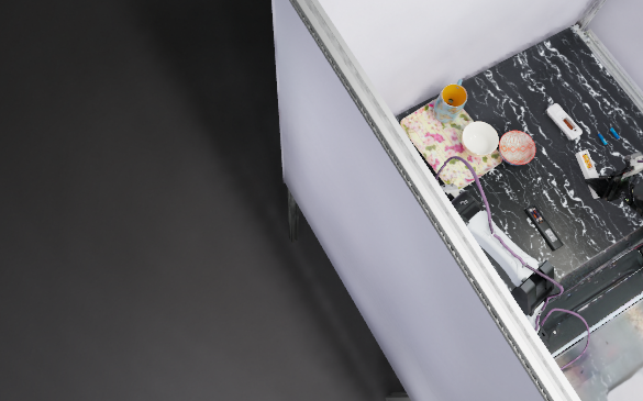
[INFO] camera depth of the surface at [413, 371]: 4.8 feet
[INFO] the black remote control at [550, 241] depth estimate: 5.7 feet
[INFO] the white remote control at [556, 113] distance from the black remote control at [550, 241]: 1.4 feet
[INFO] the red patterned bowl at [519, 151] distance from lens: 6.0 feet
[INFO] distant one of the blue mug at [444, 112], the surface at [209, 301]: the surface at [209, 301]
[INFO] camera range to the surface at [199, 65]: 9.1 feet
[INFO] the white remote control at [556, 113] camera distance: 6.1 feet
